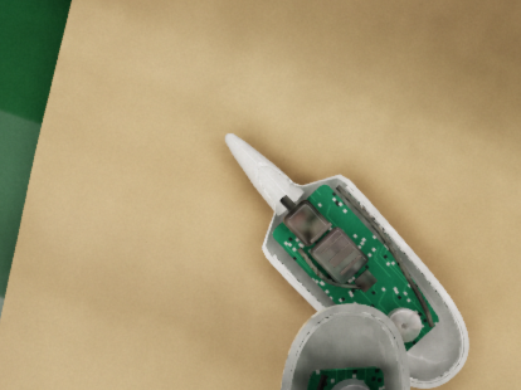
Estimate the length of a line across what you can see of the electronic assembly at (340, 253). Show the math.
True size ≈ 11.5 cm
Opposite edges: (226, 135), (456, 373)
Apparent size = √((456 - 226)² + (373 - 135)²) = 331 px
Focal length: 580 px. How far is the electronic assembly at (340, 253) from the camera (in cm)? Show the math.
Distance = focal length × true size / apparent size = 580 × 11.5 / 331 = 20.2 cm
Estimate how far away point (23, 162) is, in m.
0.227
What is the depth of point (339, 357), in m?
0.160
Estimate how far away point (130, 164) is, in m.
0.205
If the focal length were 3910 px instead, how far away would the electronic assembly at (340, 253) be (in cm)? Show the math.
Distance = focal length × true size / apparent size = 3910 × 11.5 / 331 = 135.8 cm
